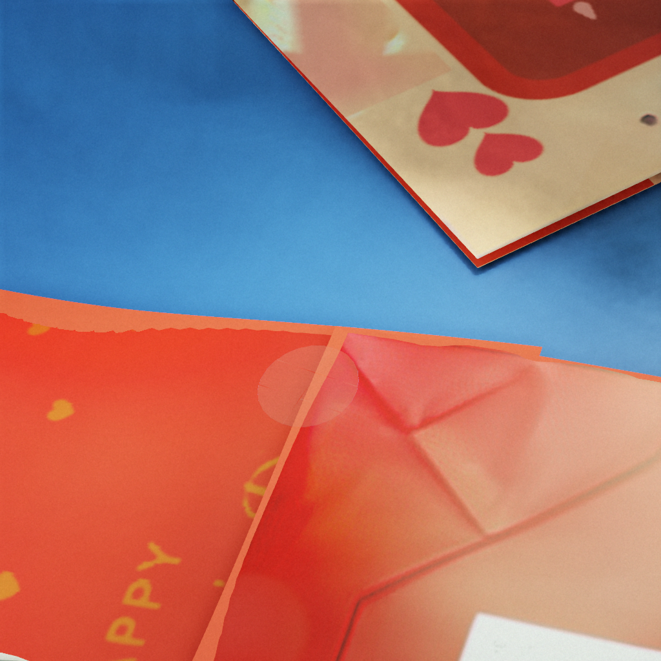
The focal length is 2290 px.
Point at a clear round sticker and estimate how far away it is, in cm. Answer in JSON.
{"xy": [318, 394], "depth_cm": 51.9}
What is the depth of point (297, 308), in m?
0.567
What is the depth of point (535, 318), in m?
0.554
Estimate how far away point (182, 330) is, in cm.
55.5
